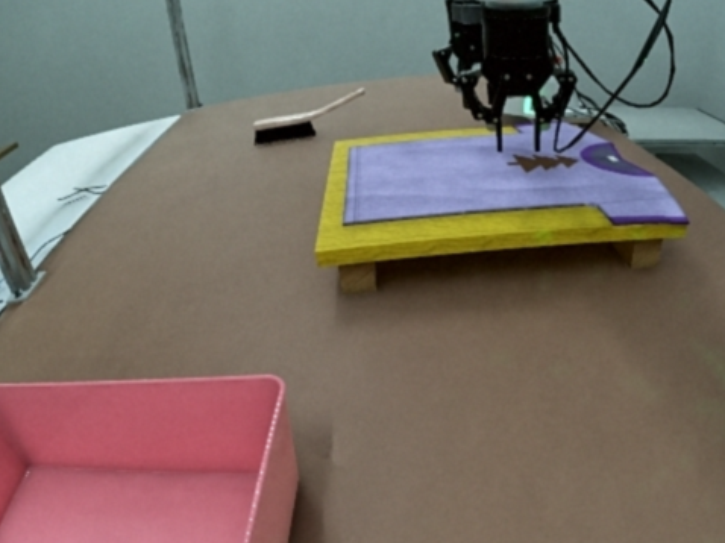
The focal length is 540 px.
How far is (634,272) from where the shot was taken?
0.622 meters

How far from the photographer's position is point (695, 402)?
0.424 metres

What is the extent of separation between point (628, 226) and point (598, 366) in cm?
19.0

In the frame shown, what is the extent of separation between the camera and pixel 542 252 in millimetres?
686

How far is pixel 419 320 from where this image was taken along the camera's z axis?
1.935 ft

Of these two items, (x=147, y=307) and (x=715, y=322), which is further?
(x=147, y=307)

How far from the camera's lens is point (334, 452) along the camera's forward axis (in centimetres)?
44.2

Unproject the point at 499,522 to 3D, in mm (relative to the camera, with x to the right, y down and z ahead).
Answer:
(99, 184, 359)

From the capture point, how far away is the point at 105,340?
64.2cm

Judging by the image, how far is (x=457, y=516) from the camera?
0.370 m

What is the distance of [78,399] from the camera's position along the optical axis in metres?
0.413

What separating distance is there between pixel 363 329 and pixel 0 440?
40.0 cm

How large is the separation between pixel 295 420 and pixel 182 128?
1375 millimetres

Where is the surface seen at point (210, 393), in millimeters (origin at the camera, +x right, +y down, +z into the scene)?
(-117, 90, 395)

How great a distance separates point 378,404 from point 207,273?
37.3cm

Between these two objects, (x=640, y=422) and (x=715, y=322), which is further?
(x=715, y=322)

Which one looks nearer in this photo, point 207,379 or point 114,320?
point 207,379

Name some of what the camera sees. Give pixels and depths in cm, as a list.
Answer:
- yellow rectangular platform (443, 232): 60.3 cm
